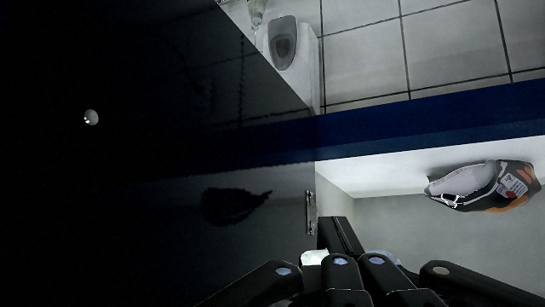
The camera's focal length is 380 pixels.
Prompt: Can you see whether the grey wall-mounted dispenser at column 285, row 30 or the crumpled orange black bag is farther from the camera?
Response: The grey wall-mounted dispenser

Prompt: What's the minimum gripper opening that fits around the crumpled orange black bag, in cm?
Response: Around 7.1 cm

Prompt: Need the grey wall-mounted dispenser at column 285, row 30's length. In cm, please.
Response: Around 14.2 cm

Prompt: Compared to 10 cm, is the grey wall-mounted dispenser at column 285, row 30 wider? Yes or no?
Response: No

